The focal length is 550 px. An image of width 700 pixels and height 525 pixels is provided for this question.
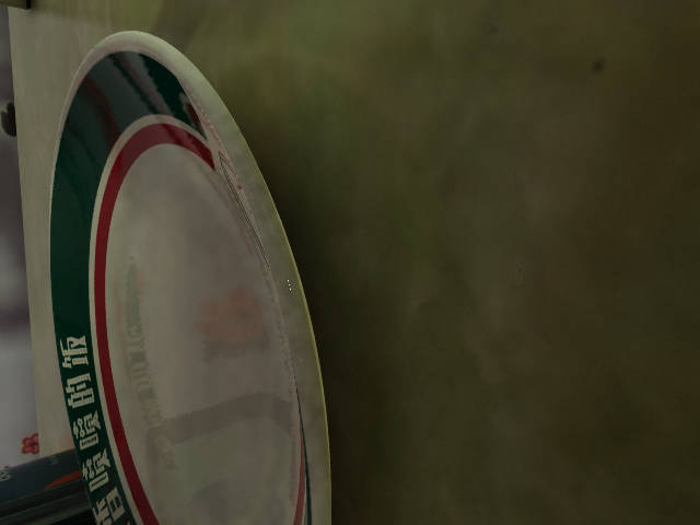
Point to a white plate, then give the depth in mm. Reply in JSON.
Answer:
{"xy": [241, 433], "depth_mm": 162}

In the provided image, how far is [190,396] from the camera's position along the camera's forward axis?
187mm

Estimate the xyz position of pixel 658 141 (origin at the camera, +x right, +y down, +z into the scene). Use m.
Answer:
(0.042, -0.016, 0.074)

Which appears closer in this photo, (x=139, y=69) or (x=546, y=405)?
(x=546, y=405)

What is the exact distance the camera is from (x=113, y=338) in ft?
0.79

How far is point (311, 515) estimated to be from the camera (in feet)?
0.34

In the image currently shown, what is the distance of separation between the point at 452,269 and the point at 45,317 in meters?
0.37

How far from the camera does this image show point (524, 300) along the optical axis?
92 mm

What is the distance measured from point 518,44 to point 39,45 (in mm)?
320

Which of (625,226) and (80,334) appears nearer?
(625,226)

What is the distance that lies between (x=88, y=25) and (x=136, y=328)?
14.0 centimetres

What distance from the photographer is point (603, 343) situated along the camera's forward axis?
83mm

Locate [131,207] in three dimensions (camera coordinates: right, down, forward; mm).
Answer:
(-83, -21, 209)

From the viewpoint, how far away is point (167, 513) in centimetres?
21.0

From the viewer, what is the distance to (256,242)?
0.454 ft

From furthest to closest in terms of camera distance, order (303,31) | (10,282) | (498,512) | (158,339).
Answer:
(10,282) → (158,339) → (303,31) → (498,512)

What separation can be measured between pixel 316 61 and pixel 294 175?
0.091 feet

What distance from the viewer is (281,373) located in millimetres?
139
